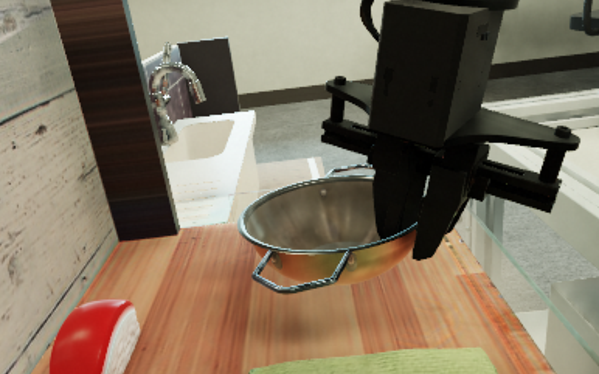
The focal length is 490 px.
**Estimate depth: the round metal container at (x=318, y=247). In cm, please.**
27.1cm.

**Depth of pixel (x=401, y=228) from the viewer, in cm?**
21.2cm.

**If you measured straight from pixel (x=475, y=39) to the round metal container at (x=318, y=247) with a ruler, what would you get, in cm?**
14.9cm.

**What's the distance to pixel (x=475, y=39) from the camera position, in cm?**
15.5cm.

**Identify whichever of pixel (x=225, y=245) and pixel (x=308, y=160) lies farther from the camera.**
Pixel (x=308, y=160).

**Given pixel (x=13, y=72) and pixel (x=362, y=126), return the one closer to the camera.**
Pixel (x=362, y=126).

